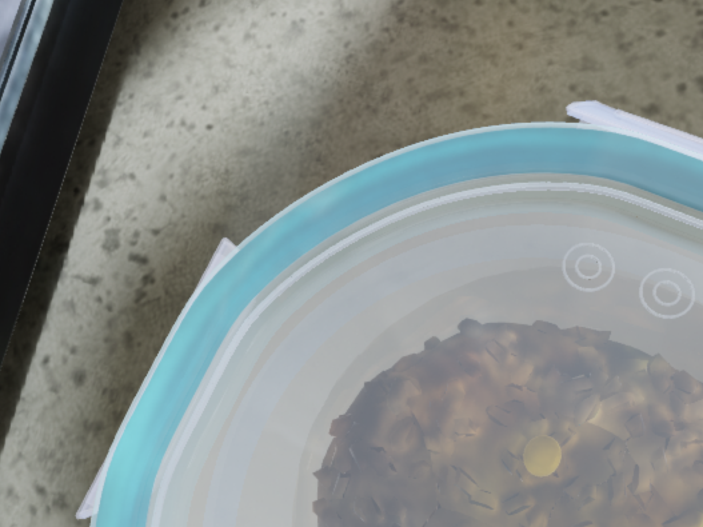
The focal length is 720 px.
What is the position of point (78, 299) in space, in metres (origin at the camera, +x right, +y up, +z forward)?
(-0.090, -0.012, 0.245)

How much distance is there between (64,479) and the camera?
0.752 feet

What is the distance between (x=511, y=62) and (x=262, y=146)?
86mm

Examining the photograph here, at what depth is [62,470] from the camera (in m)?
0.230

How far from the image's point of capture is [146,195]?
249mm

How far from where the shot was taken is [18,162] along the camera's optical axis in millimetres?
204

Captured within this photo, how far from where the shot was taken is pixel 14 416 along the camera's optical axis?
239 millimetres

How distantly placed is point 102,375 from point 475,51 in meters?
0.159

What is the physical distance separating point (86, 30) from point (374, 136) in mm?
91

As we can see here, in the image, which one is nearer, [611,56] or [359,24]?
[611,56]

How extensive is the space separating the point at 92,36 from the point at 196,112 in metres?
0.041

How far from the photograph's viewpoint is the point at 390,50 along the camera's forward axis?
0.793ft

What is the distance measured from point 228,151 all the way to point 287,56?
0.038 meters

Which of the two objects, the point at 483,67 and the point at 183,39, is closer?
the point at 483,67

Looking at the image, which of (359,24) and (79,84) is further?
(359,24)

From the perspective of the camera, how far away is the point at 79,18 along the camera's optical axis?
0.217 meters

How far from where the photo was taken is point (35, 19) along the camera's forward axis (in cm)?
19.4

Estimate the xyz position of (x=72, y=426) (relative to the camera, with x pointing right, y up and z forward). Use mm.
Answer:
(-88, -52, 233)

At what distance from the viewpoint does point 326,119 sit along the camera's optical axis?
0.789 feet

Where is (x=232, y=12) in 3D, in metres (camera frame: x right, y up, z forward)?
(-0.041, 0.088, 0.260)

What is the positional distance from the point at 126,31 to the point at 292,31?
2.49 inches
